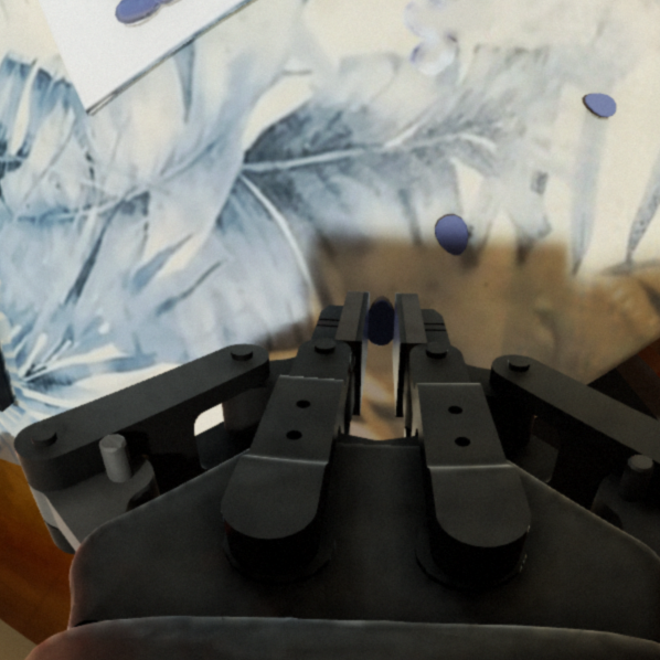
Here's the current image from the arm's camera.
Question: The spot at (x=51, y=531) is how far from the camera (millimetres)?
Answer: It's 83 millimetres away.

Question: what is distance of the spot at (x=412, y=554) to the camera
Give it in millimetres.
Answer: Roughly 64 millimetres.

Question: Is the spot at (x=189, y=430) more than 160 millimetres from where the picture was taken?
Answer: No.

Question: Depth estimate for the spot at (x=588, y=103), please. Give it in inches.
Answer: About 6.0 inches.

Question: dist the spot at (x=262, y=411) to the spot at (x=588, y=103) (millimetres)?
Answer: The distance is about 152 millimetres.

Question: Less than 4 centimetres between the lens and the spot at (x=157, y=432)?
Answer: No.

